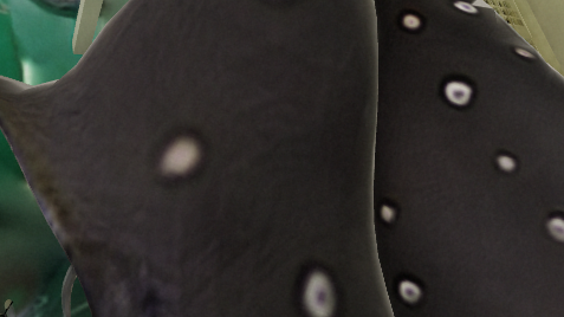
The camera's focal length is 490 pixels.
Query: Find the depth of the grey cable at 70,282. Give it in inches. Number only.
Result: 15.1
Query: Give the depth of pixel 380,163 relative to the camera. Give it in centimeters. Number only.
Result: 13.8
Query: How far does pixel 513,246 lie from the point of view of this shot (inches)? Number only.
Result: 5.2
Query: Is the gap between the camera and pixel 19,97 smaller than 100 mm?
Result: yes
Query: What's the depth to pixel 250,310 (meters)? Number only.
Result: 0.063
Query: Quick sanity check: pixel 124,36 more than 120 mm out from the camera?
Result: no
